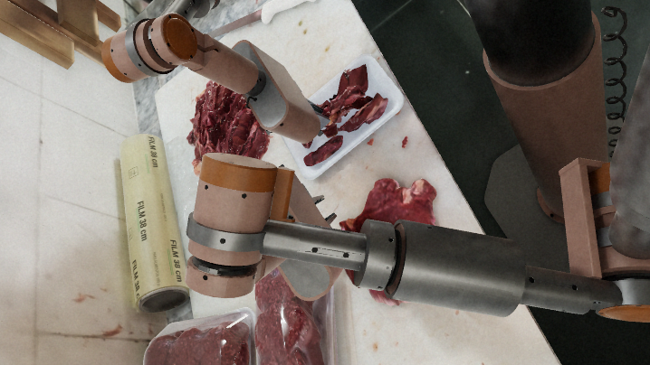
(1) Tell me: the surface at (459, 264) or the beef strip at pixel (350, 95), which is nearer the camera?
Solution: the surface at (459, 264)
(2) Quick check: how far is the beef strip at pixel (350, 95) from the surface at (228, 253)?
Solution: 449 mm
(3) How much distance separates the camera from the surface at (228, 253)?
Solution: 303 mm
(4) Give the depth of the surface at (334, 221) relative to the camera.
Solution: 714 mm
(5) For this image, is the surface at (329, 80) less than 530 mm away from the camera?
Solution: no
(6) In this picture, how far from the camera is the surface at (632, 148)?
Solution: 231 mm
